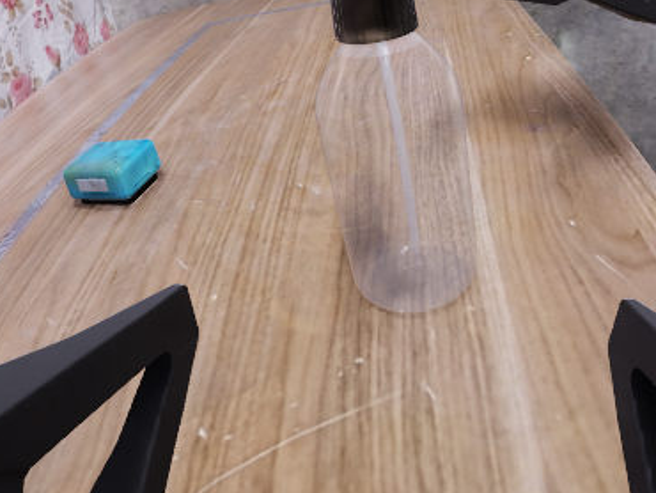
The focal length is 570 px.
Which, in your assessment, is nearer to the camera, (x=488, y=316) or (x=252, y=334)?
(x=488, y=316)

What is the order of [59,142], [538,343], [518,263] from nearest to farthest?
[538,343] → [518,263] → [59,142]

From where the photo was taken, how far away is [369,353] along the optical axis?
0.805ft

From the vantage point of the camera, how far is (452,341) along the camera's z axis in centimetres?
24.0

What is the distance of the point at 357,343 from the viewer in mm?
252

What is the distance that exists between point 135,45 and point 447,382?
87.7 centimetres

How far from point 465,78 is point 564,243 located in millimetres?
253

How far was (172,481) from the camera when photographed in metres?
0.21

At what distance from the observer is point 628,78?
1.09 metres

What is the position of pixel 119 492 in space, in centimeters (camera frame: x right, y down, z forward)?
(-4.1, 4.6, 9.7)

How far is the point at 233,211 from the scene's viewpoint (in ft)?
1.22

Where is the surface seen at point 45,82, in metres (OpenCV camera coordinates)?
(-0.483, -0.256, 0.858)

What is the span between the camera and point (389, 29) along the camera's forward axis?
0.629 feet

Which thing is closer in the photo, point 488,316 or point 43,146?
point 488,316

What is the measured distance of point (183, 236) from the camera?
0.36 m

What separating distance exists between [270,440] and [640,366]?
6.30 inches

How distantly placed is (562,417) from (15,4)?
0.95m
